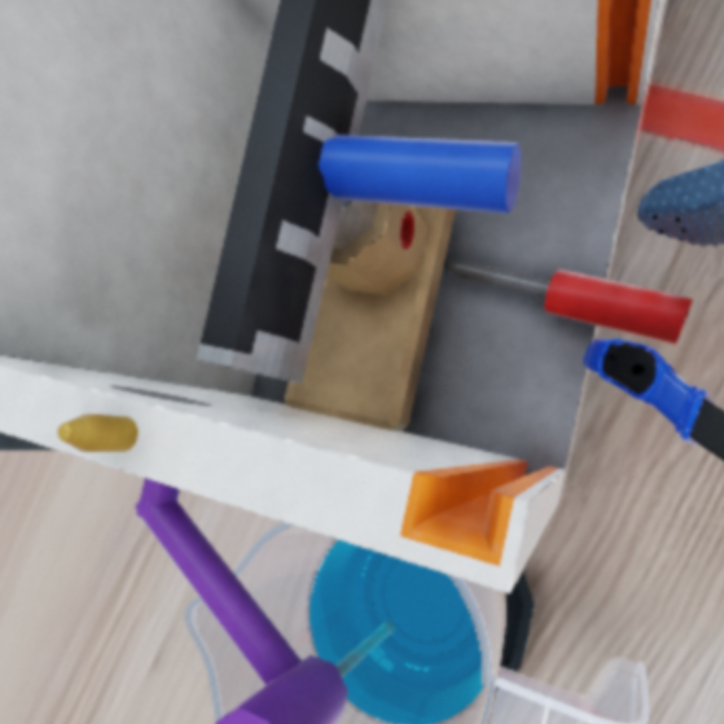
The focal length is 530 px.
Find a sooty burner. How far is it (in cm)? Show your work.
Position in the image: (308, 65)
Endpoints: (249, 131), (516, 194)
Span in pixels = √((516 - 249)² + (194 - 131)²) = 274 px
Real span ≈ 6.6 cm
Depth = focal length · real span / span in pixels = 530 · 6.6 / 274 = 12.8 cm
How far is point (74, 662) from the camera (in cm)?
30.1
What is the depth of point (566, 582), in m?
0.23
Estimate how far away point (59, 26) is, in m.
0.12
